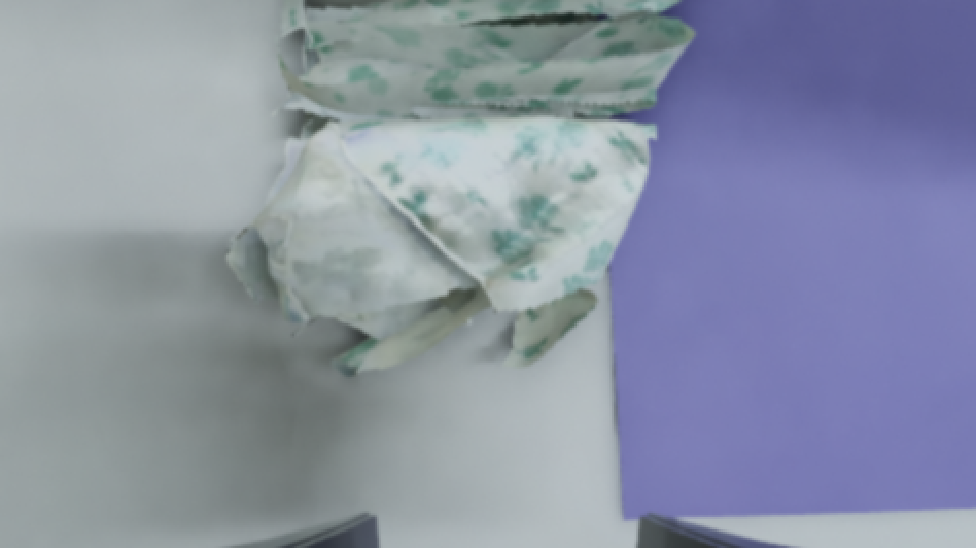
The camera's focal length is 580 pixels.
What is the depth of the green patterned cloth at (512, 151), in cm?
21.0
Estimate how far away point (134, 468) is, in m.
0.270
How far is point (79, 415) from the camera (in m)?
0.267
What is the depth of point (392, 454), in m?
0.267
